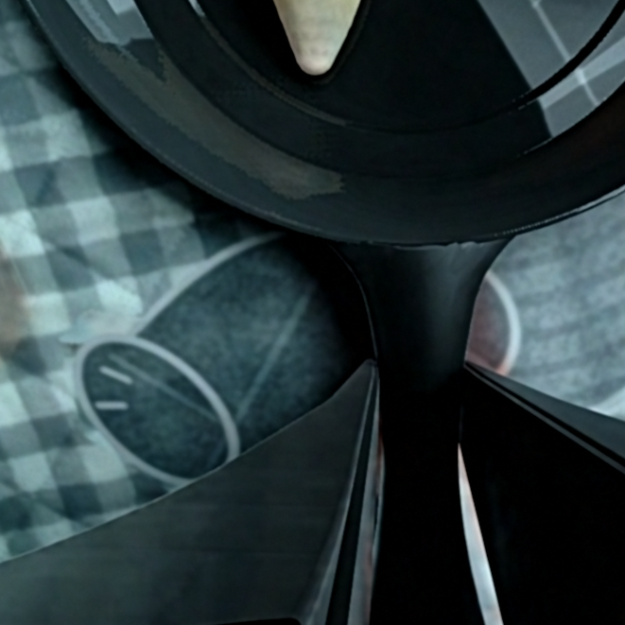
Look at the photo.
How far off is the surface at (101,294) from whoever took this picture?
112 mm.
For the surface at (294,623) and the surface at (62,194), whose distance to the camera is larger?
The surface at (62,194).
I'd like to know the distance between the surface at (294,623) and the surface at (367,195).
71 mm.
